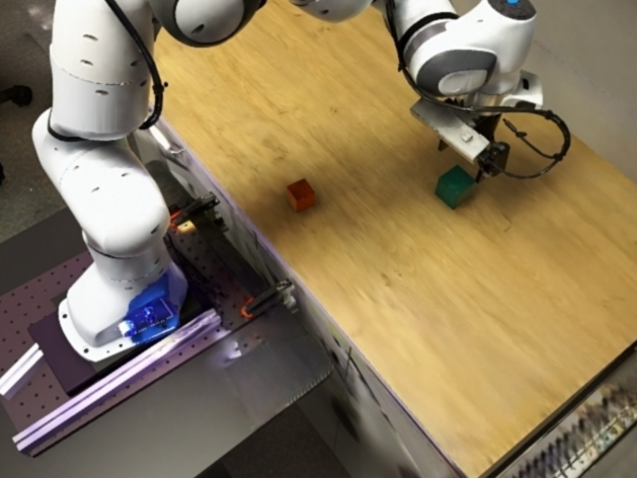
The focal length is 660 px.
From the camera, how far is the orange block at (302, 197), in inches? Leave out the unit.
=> 46.9
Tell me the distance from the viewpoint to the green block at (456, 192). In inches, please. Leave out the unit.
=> 46.9
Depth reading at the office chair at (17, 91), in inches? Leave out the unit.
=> 97.3
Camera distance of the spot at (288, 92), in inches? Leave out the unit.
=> 54.6
